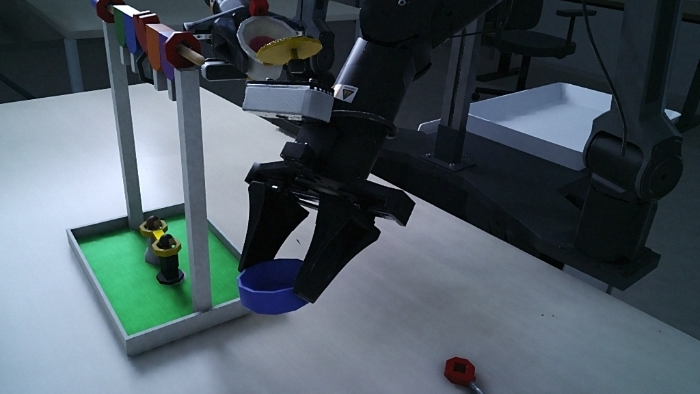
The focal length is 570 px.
- depth check: point (510,276) vs the green tray at (207,293), which is farther
- point (510,276)
- depth check: the blue dish at (262,289) vs the bell at (252,33), which is farther
- the bell
- depth check: the groom at (167,270) vs point (320,392), which is farther
- the groom at (167,270)
- depth check: the red octagonal ring at (449,367) vs point (503,245), which is farther
- point (503,245)
- depth check: point (72,289) vs the heart at (138,20), which is farther
- point (72,289)
